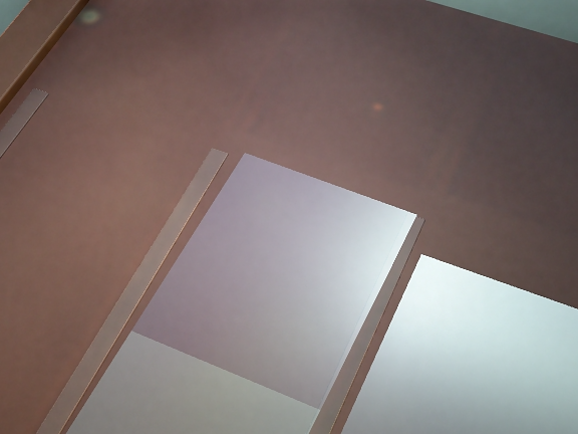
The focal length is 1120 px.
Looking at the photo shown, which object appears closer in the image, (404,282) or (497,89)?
(404,282)

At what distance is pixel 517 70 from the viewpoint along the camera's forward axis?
260 millimetres

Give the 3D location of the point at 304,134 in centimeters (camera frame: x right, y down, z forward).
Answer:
(0.3, -1.8, 24.9)

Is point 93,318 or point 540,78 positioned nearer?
point 93,318

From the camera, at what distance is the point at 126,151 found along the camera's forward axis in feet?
0.81

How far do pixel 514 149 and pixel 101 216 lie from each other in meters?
0.09

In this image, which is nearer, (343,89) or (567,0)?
(343,89)

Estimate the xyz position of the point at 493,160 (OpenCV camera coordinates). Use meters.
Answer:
(0.045, -0.012, 0.244)

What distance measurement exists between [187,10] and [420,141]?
0.225ft

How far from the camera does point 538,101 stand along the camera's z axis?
25.5 cm

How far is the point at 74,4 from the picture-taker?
0.27 metres

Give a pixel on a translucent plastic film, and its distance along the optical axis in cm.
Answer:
[268, 285], 22.2 cm

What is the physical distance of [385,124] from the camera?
25.0 centimetres

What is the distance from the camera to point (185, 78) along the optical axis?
0.848 ft

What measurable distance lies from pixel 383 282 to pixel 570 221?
0.04m

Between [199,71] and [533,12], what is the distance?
0.303ft

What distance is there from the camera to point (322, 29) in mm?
269

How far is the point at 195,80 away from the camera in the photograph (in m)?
0.26
